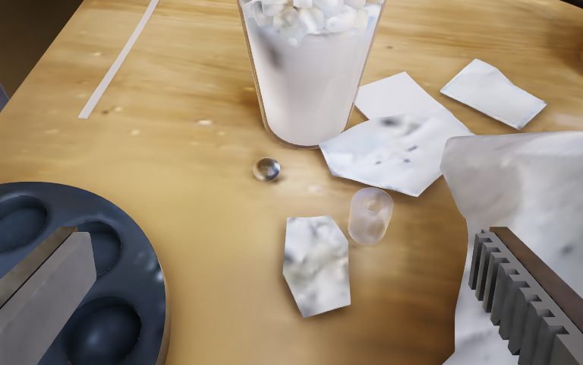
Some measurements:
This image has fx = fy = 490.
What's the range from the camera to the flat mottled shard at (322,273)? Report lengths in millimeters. 261 mm or so.
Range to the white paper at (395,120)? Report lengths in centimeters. It's 33.8 cm away.
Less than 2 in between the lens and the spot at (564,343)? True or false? false
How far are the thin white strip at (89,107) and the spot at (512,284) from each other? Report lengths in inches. ~13.2 in
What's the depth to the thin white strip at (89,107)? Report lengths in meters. I'd estimate 0.354 m.
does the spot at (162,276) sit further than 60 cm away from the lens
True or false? false
